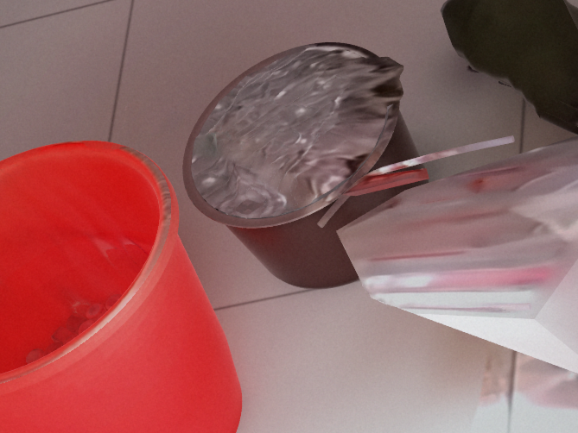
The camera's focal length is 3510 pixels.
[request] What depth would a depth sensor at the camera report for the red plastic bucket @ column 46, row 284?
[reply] Somewhere near 432 cm.
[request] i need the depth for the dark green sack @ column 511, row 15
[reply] Estimated at 429 cm.
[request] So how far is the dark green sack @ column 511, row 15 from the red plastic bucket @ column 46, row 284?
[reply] Best guess: 66 cm.
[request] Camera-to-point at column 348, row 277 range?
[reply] 430 cm.
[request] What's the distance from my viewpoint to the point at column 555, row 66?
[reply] Depth: 422 cm.
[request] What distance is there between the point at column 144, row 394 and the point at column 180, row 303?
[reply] I'd say 11 cm.
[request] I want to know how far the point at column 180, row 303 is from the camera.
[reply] That's 407 cm.
